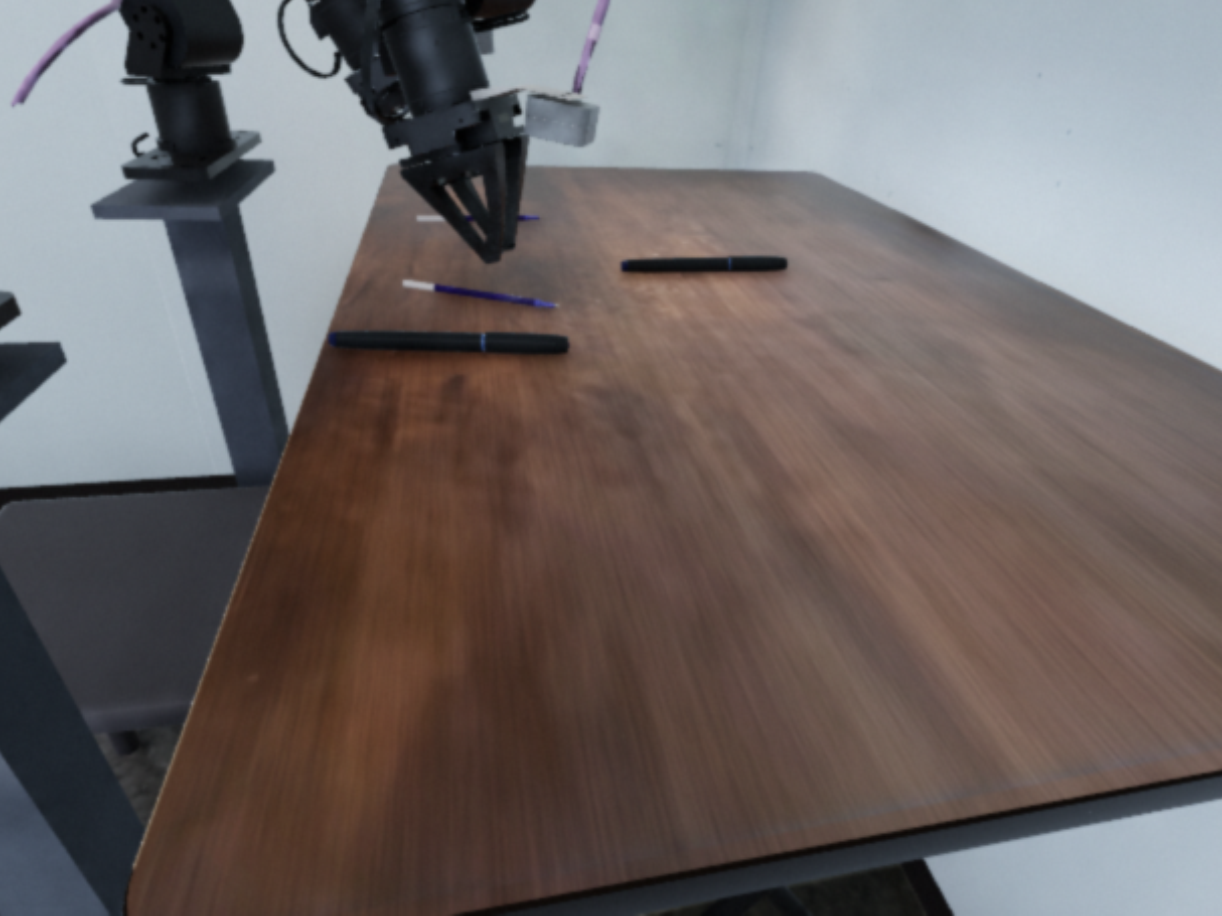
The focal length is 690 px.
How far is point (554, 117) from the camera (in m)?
0.43
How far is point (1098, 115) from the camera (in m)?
0.57
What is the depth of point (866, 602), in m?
0.27
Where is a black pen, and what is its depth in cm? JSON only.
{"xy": [472, 345], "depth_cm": 43.5}
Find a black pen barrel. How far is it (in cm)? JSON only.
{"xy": [647, 264], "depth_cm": 58.5}
